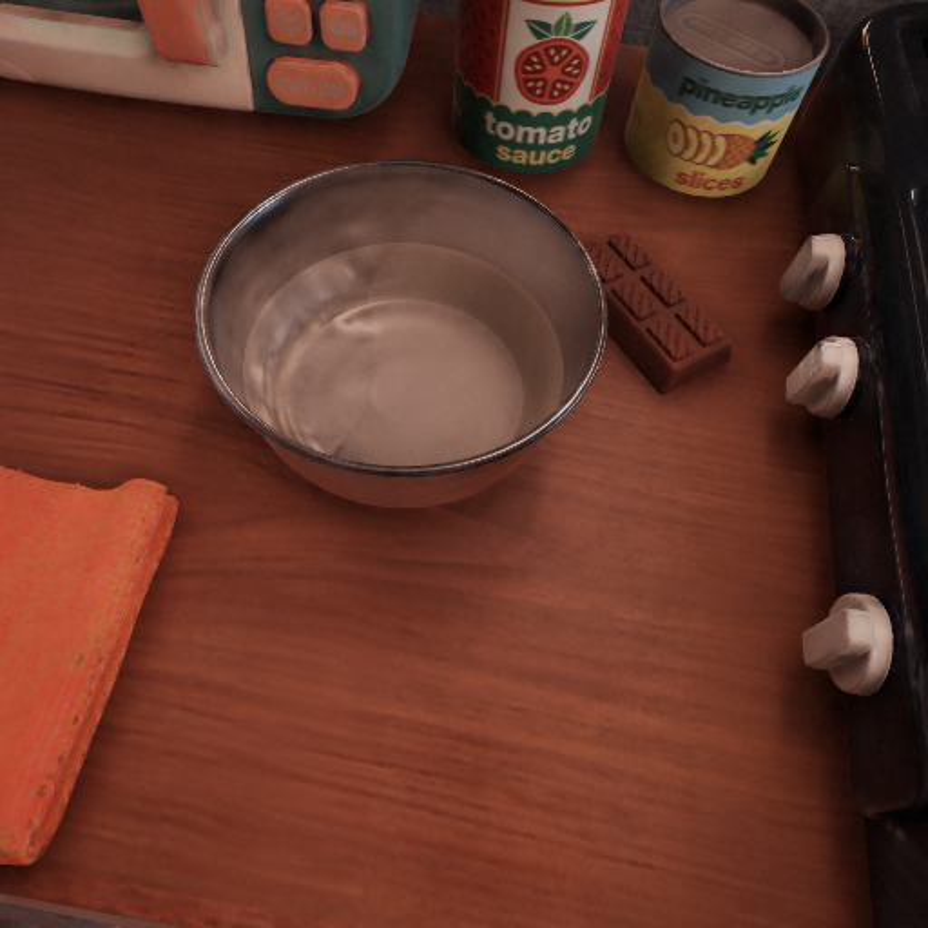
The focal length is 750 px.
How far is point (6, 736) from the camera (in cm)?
19.1
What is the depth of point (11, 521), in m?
0.220
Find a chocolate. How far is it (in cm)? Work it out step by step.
Position in the image: (635, 307)
Endpoints: (589, 244), (701, 375)
Size in pixels = √((701 - 589)² + (375 - 244)²) = 172 px
Physical size ≈ 6.5 cm
Depth = focal length × physical size / size in pixels = 750 × 6.5 / 172 = 28.3 cm
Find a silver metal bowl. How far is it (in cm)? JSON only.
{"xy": [461, 314], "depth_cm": 27.8}
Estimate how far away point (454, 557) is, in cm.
23.3
